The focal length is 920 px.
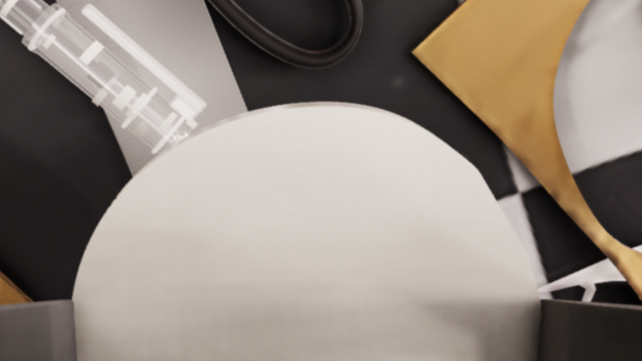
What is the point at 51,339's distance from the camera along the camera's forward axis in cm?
12.3

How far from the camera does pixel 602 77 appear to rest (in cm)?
19.8

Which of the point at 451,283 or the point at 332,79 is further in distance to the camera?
the point at 332,79

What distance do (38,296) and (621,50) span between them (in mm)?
138

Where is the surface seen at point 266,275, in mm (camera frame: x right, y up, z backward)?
(-8, -14, -136)

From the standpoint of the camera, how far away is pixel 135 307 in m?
0.137

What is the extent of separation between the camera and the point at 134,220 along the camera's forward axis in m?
0.133

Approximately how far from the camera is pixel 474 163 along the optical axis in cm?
20.2

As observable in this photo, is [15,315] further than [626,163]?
No

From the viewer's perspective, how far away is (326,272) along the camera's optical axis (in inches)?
5.38

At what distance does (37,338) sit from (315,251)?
0.135ft

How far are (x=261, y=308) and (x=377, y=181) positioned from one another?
26 mm

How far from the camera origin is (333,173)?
13.3cm

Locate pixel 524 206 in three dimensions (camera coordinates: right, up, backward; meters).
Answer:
(0.045, -0.006, -0.205)

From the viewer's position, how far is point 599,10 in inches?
7.66

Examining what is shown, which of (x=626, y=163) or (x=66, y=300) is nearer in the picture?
(x=66, y=300)
